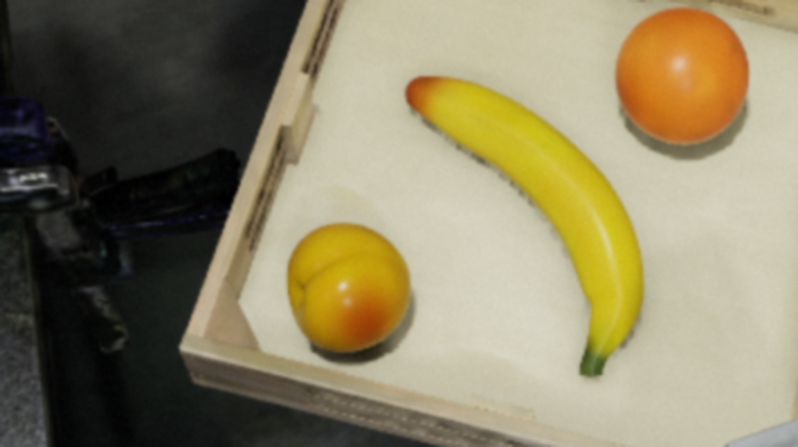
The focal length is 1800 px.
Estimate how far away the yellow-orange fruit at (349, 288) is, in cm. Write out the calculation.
Physical span ≈ 6.2 cm
Opposite edges: (349, 222), (349, 352)
Span in the image = 352 − 222 = 130 px
Depth = focal length × physical span / span in the image = 1800 × 6.2 / 130 = 85.8 cm
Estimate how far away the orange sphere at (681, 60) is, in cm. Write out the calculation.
Physical span ≈ 7.0 cm
Opposite edges: (681, 7), (681, 143)
Span in the image = 143 − 7 = 136 px
Depth = focal length × physical span / span in the image = 1800 × 7.0 / 136 = 92.6 cm
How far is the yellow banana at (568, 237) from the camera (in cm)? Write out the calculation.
Physical span ≈ 15.4 cm
Opposite edges: (469, 81), (629, 331)
Span in the image = √((629 − 469)² + (331 − 81)²) = 297 px
Depth = focal length × physical span / span in the image = 1800 × 15.4 / 297 = 93.3 cm
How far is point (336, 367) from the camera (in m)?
0.89
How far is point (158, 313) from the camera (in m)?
1.64
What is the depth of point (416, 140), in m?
0.95
